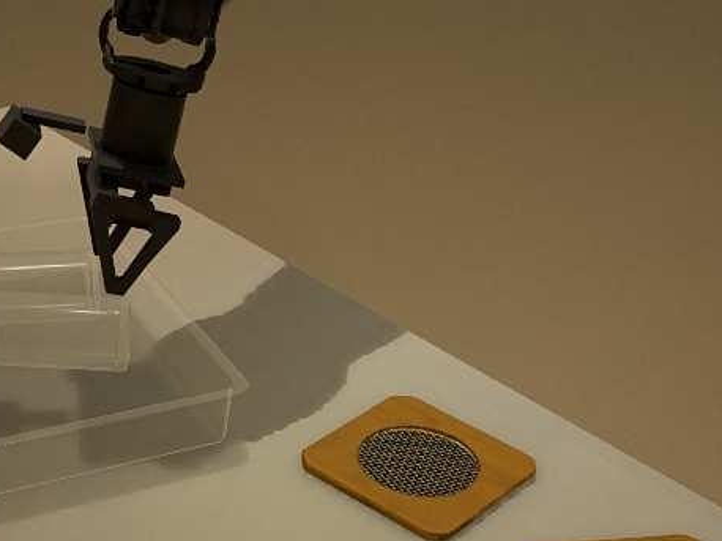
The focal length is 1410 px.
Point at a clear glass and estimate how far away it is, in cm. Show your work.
Position in the image: (32, 319)
Endpoints: (54, 367), (58, 293)
Size in pixels = √((58 − 54)² + (367 − 293)²) = 74 px
True size ≈ 6.1 cm
Distance = focal length × true size / size in pixels = 1410 × 6.1 / 74 = 116.2 cm
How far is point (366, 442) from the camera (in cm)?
114.2
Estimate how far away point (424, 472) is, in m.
1.115
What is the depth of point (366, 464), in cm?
111.7
